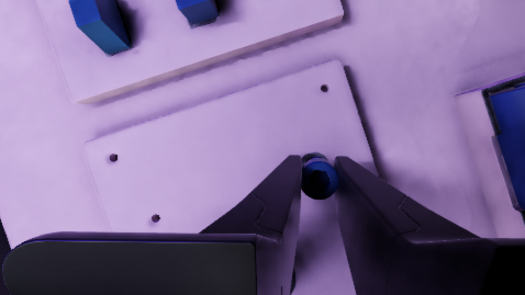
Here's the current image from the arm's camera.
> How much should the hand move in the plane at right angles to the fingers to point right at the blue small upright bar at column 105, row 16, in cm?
left: 7.5 cm, then up: 4.9 cm
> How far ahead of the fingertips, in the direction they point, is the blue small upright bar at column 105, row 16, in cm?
approximately 2.7 cm
